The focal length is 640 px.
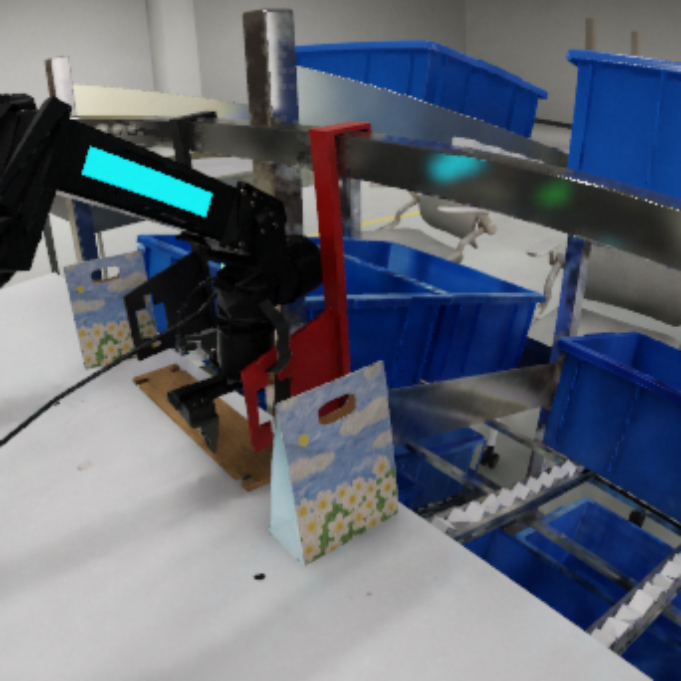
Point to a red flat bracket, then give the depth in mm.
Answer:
(315,345), 637 mm

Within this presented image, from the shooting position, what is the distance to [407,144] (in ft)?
1.656

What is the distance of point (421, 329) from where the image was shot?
3.508 ft

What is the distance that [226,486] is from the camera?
656mm

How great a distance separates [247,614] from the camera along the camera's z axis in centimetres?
49.8

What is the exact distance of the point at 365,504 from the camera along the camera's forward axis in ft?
1.929

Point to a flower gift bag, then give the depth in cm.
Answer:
(355, 484), 57.6 cm

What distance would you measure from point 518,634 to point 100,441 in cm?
52.5

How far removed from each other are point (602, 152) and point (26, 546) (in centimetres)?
82.0

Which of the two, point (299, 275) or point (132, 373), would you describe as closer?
point (299, 275)

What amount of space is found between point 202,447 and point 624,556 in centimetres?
104.1

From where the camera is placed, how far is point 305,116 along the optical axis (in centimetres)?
68.8

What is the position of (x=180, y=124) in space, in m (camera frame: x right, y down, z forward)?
(-0.185, -0.267, 0.736)

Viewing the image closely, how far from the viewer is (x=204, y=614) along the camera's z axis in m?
0.496

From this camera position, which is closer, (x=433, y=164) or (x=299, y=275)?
(x=433, y=164)

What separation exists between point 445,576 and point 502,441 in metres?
1.619

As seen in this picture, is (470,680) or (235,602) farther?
(235,602)

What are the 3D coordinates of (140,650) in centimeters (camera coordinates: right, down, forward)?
(-15.8, 24.9, 45.6)

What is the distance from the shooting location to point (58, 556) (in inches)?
21.64
